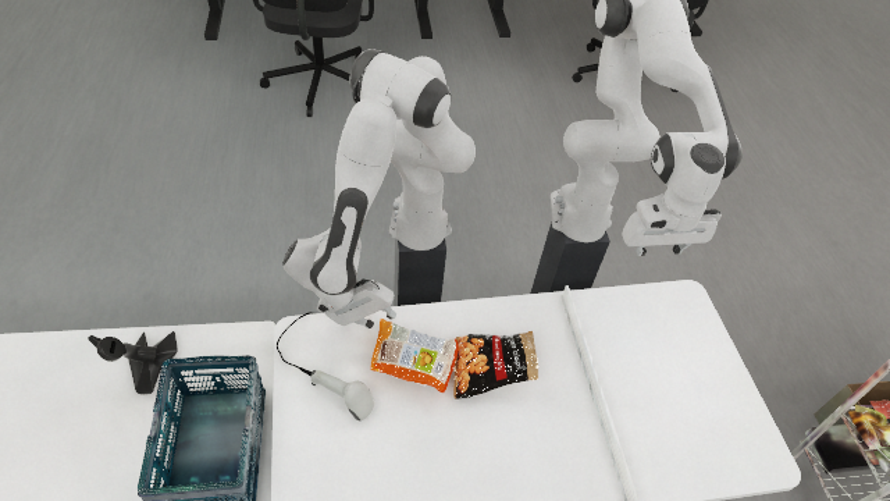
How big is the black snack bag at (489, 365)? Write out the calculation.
Physical size ≈ 20.5 cm
Edges: (454, 367), (538, 363)
Size in pixels = √((538 - 454)² + (367 - 363)²) = 84 px
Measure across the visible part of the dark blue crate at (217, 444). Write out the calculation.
Physical size ≈ 24.9 cm
Edges: (151, 424), (262, 433)
Size in pixels = √((262 - 151)² + (433 - 424)²) = 111 px
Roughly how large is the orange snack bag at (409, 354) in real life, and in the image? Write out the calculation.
Physical size ≈ 19.8 cm
Edges: (375, 345), (453, 366)
Size in pixels = √((453 - 375)² + (366 - 345)²) = 81 px
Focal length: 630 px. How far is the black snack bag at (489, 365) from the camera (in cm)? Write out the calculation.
Depth = focal length · physical size / size in pixels = 630 · 20.5 / 84 = 153.8 cm
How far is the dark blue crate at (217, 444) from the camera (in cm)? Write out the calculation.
Depth = focal length · physical size / size in pixels = 630 · 24.9 / 111 = 141.3 cm
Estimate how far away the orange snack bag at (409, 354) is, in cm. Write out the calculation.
Depth = focal length · physical size / size in pixels = 630 · 19.8 / 81 = 154.0 cm
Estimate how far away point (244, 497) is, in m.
1.293
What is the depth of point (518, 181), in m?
3.145
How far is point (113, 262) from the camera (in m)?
2.656
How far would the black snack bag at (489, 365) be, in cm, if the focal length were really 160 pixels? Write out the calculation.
Depth = focal length · physical size / size in pixels = 160 · 20.5 / 84 = 39.0 cm
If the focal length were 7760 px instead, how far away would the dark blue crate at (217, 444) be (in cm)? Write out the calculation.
Depth = focal length · physical size / size in pixels = 7760 · 24.9 / 111 = 1740.8 cm
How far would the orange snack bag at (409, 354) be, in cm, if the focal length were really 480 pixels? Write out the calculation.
Depth = focal length · physical size / size in pixels = 480 · 19.8 / 81 = 117.3 cm
